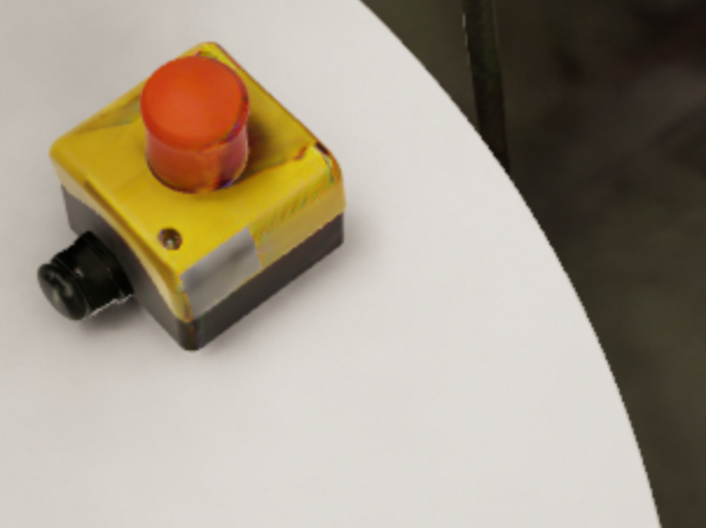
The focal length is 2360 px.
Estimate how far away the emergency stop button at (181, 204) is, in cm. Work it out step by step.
True span ~ 11.1 cm
Edges: (49, 303), (297, 119)
Apparent span = sqrt((297 - 49)**2 + (303 - 119)**2) = 309 px
Depth = focal length * true span / apparent span = 2360 * 11.1 / 309 = 84.8 cm
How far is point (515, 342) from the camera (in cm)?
87.5
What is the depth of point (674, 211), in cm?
174.3
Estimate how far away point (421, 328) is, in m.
0.876
